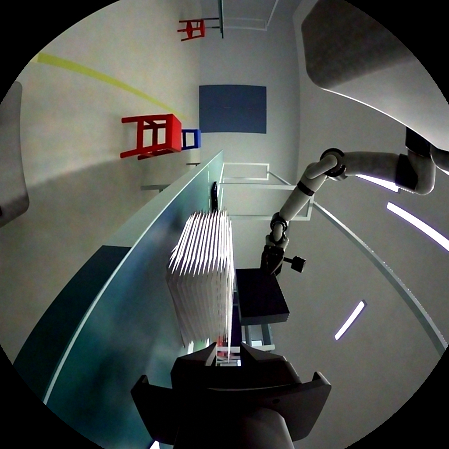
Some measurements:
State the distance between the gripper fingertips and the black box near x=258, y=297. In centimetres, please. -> 24.6 cm.
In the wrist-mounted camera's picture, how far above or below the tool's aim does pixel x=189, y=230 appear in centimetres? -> Up: 12.4 cm.
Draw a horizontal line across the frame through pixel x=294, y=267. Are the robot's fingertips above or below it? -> Below.
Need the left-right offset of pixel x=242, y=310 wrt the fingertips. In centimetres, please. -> Right: 3.4 cm.
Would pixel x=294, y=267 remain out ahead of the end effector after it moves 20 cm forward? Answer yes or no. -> Yes.
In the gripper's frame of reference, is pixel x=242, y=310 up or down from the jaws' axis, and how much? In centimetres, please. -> Down: 3.5 cm.
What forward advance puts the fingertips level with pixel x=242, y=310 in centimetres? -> 20.2 cm.
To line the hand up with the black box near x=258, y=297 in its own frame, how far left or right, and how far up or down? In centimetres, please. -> Right: 7.4 cm and down: 1.6 cm.
